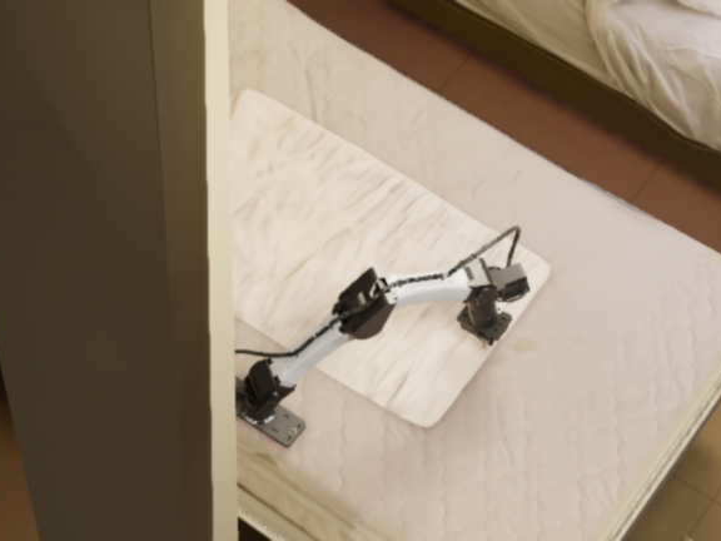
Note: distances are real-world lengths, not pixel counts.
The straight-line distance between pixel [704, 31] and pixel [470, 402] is 1.1 meters.
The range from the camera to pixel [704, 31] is 4.7 meters.
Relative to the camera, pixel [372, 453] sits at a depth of 4.2 meters.
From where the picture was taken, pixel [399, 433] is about 4.2 meters away.
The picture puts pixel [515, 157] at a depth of 4.6 meters.
